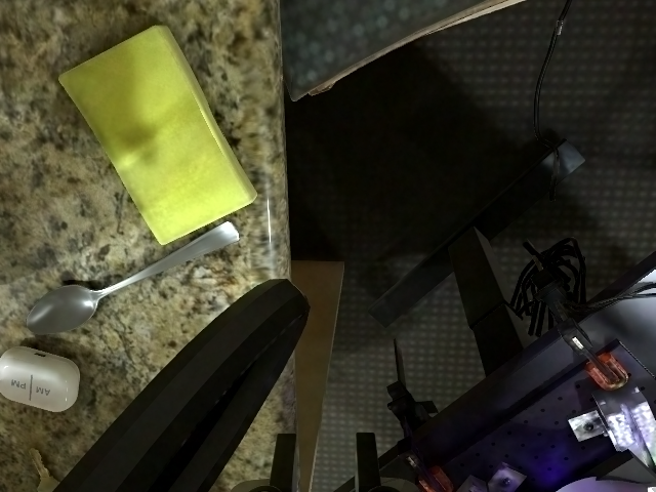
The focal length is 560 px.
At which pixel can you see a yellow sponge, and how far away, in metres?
[166,103], 0.329 metres

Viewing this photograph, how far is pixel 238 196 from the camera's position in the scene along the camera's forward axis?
0.347 metres

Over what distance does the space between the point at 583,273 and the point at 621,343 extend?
90 mm

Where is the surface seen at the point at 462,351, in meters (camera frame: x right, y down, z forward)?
(0.359, 0.280, 1.480)

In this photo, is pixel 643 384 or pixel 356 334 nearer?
pixel 643 384

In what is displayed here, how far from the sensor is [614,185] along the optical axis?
1280 millimetres

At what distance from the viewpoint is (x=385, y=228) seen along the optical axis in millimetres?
1369

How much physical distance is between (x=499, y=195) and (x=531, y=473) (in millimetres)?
703

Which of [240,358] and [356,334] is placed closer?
[240,358]

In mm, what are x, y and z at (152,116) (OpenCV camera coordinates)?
(-105, -77, 332)

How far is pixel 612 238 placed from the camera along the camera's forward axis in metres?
1.328

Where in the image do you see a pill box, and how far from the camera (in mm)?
(58, 377), 409 mm

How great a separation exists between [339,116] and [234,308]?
1248 mm

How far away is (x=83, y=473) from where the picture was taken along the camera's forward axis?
51 mm

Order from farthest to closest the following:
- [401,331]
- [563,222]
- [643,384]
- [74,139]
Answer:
[401,331] > [563,222] > [643,384] > [74,139]

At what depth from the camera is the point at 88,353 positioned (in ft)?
1.391

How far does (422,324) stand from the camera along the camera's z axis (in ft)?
4.792

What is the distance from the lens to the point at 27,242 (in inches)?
15.45

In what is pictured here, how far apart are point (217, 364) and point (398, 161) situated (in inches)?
50.15

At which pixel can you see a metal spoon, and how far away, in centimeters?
[63,310], 40.6 centimeters
